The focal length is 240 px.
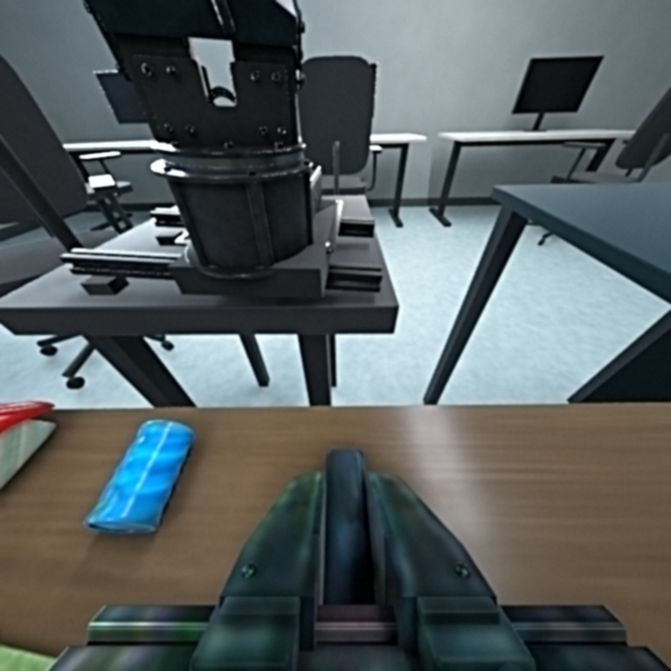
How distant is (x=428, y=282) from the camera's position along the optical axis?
1.659 meters

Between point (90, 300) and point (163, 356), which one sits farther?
point (163, 356)

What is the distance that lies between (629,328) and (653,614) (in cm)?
189.6

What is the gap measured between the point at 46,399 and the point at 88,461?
144.5 centimetres

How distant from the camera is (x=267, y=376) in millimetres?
1028

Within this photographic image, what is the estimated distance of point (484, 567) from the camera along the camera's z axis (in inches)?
3.28

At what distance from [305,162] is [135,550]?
22.8 centimetres

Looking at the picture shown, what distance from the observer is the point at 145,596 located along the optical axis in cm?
8.0

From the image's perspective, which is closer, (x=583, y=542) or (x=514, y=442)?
(x=583, y=542)

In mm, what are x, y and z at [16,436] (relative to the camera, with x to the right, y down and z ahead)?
(-146, 46, 108)

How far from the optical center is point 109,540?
3.58 inches

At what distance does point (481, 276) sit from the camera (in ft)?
1.835

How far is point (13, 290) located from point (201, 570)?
4.230 ft

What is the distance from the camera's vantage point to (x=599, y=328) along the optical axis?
4.181 feet

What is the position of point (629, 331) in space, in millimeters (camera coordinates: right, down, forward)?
(1553, -21, 1250)

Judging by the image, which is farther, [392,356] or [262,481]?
[392,356]

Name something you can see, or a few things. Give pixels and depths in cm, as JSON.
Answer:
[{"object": "blue cylinder", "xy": [167, 444], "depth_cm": 9.8}]

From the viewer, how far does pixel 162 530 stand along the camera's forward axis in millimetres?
93
